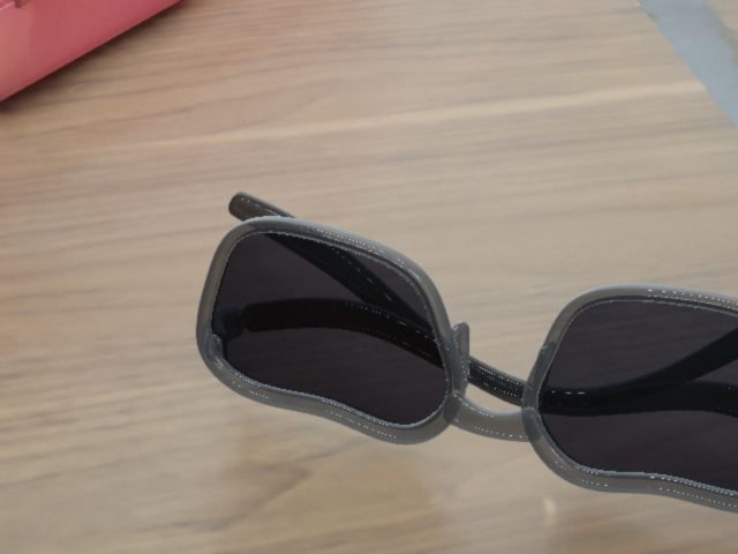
(1) How much is the distance from the spot at (483,540) to the glasses at (278,328)?
Solution: 0.065 m
(2) How far off is the spot at (31,486) from whoever took this picture?
Solution: 0.523 m
(3) Say the depth of the spot at (686,267).
Solution: 0.595 m
(4) What's the z-distance of the glasses at (278,328) from the camera?
Solution: 0.534 m
(5) Quick one: the spot at (193,272) nearer the lens than the spot at (483,540)?
Solution: No
(6) Along the viewing direction, how far away is the spot at (710,252)?
Solution: 0.601 m
(7) How far away from the viewer does the spot at (114,176) sit?
Solution: 0.644 m
